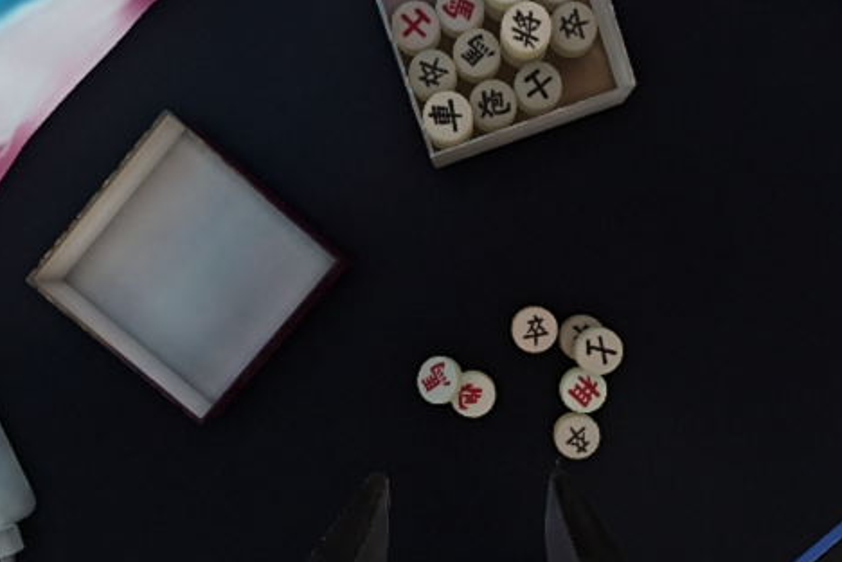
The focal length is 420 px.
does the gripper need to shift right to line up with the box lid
No.
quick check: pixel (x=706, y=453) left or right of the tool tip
right
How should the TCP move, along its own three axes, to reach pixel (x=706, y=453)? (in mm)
140 to the right; 121 down; 116 forward
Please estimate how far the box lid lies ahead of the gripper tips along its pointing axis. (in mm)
159
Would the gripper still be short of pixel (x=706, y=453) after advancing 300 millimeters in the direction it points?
No.
